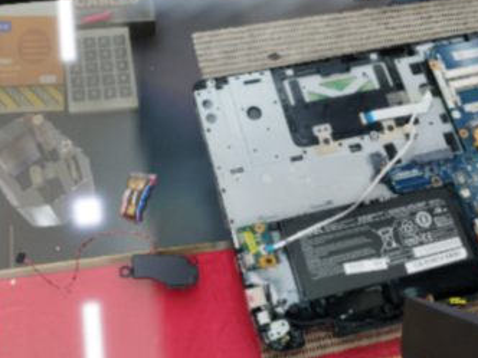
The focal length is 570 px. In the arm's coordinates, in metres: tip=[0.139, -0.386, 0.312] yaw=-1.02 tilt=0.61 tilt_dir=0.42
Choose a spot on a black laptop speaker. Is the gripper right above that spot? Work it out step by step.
Black laptop speaker: pixel (169, 273)
Going straight down, the gripper lands at: (156, 340)
Error right in the image ≈ 0.009 m
Error up in the image ≈ 0.051 m
Image right, in the arm's axes = (cos(yaw), sin(yaw)) = (cos(-1.02), sin(-1.02)) = (0.523, -0.852)
Image up, in the arm's axes = (-sin(yaw), cos(yaw)) = (0.852, 0.523)
Move = error right × image right + error up × image up = 0.009 × (0.523, -0.852) + 0.051 × (0.852, 0.523) = (0.048, 0.019) m
New position = tip + move = (0.139, -0.386) + (0.048, 0.019) = (0.187, -0.367) m
Distance to move = √(0.048² + 0.019²) = 0.052 m
Lined up (within 0.02 m)? 0.052 ≥ 0.02, so no
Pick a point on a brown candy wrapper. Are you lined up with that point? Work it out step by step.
Brown candy wrapper: pixel (131, 197)
Going straight down, the gripper lands at: (156, 340)
Error right in the image ≈ -0.024 m
Error up in the image ≈ 0.113 m
Image right, in the arm's axes = (cos(yaw), sin(yaw)) = (cos(-1.02), sin(-1.02)) = (0.523, -0.852)
Image up, in the arm's axes = (-sin(yaw), cos(yaw)) = (0.852, 0.523)
Move = error right × image right + error up × image up = -0.024 × (0.523, -0.852) + 0.113 × (0.852, 0.523) = (0.084, 0.080) m
New position = tip + move = (0.139, -0.386) + (0.084, 0.080) = (0.223, -0.306) m
Distance to move = √(0.084² + 0.080²) = 0.116 m
Lined up (within 0.02 m)? 0.116 ≥ 0.02, so no
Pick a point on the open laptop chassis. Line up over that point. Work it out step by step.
Open laptop chassis: pixel (292, 171)
Going straight down, the gripper lands at: (156, 340)
Error right in the image ≈ 0.117 m
Error up in the image ≈ 0.141 m
Image right, in the arm's axes = (cos(yaw), sin(yaw)) = (cos(-1.02), sin(-1.02)) = (0.523, -0.852)
Image up, in the arm's axes = (-sin(yaw), cos(yaw)) = (0.852, 0.523)
Move = error right × image right + error up × image up = 0.117 × (0.523, -0.852) + 0.141 × (0.852, 0.523) = (0.181, -0.026) m
New position = tip + move = (0.139, -0.386) + (0.181, -0.026) = (0.320, -0.412) m
Distance to move = √(0.181² + (-0.026)²) = 0.183 m
Lined up before moving (within 0.02 m)? 0.183 ≥ 0.02, so no
